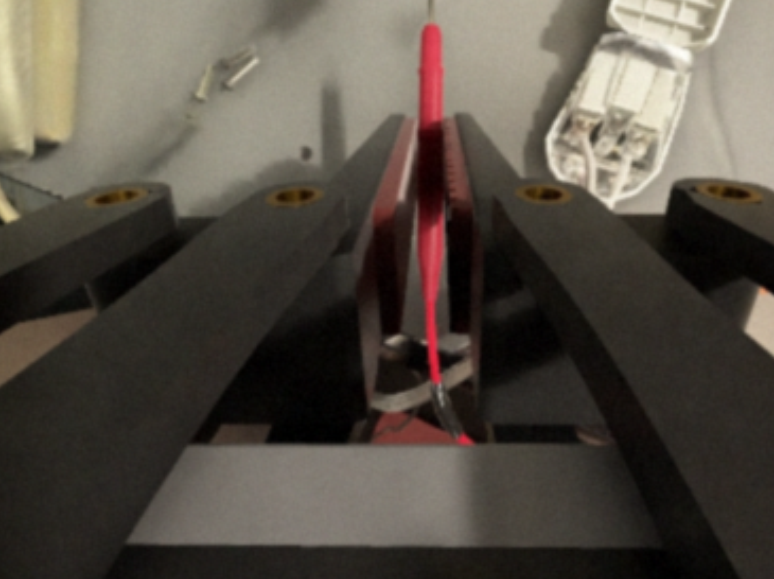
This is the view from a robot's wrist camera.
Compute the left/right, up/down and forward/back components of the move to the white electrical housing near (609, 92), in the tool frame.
right 2.6 inches, up 0.5 inches and forward 1.7 inches
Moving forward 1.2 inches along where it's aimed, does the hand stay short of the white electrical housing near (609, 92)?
yes
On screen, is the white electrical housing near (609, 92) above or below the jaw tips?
above
